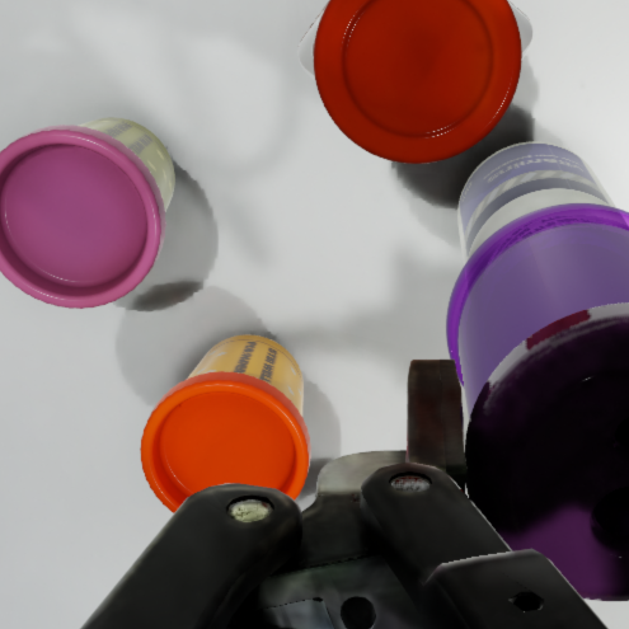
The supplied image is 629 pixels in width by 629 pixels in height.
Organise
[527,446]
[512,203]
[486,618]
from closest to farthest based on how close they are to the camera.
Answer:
[486,618] → [527,446] → [512,203]

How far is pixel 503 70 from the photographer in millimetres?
224

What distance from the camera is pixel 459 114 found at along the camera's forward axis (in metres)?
0.229

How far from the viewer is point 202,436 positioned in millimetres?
326

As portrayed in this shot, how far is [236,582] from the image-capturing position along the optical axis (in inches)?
4.26

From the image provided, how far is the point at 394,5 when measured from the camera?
0.222 metres

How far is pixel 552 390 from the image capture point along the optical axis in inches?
5.56

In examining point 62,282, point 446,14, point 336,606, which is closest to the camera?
point 336,606

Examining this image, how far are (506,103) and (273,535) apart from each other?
5.46 inches

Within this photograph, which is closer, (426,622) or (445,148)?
(426,622)

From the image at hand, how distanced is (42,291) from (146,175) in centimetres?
4.5

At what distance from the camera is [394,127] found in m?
0.231

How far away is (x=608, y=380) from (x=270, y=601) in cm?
5.4

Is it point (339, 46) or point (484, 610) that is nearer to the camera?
point (484, 610)

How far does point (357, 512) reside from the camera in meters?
0.129

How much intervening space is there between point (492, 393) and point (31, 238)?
19.4cm

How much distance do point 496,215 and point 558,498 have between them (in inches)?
5.81

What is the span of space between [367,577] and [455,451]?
2.3 cm

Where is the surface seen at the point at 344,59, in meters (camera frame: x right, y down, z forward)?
(0.006, -0.053, 0.227)

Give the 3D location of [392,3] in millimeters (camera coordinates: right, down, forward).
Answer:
(16, -64, 222)

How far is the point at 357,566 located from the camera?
0.120 metres

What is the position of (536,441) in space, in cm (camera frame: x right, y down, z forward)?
(3.0, 1.7, 14.3)

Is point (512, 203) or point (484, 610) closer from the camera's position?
point (484, 610)
